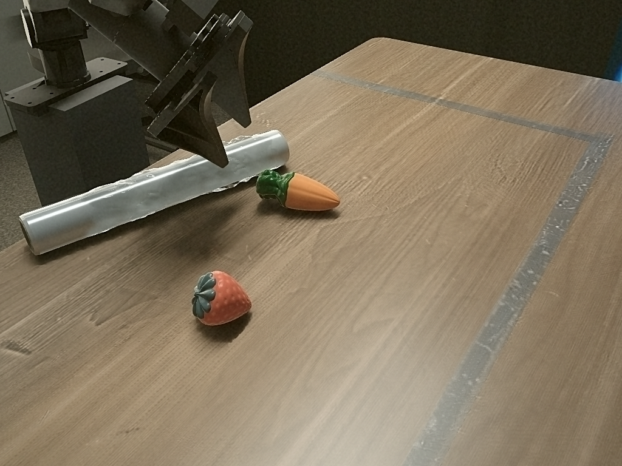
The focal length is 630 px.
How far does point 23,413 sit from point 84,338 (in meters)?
0.082

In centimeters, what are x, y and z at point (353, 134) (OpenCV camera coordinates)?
(5.7, -13.2, 83.5)

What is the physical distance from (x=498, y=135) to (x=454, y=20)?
1599 millimetres

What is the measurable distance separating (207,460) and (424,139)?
0.524 metres

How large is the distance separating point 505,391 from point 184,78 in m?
0.392

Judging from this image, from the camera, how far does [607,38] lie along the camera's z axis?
201.6 cm

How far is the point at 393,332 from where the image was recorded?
0.533 meters

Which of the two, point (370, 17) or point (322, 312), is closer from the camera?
point (322, 312)

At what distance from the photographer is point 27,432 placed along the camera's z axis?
459 millimetres

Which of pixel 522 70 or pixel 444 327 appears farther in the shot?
pixel 522 70

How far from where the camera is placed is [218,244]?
0.642 meters

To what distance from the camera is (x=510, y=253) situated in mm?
618

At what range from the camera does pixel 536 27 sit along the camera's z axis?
2.113 m

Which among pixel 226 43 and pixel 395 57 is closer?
pixel 226 43

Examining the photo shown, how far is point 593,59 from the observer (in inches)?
81.49

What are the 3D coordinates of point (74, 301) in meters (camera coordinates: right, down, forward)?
(-0.218, 0.063, 0.576)

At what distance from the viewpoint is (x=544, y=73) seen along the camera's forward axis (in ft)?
3.246
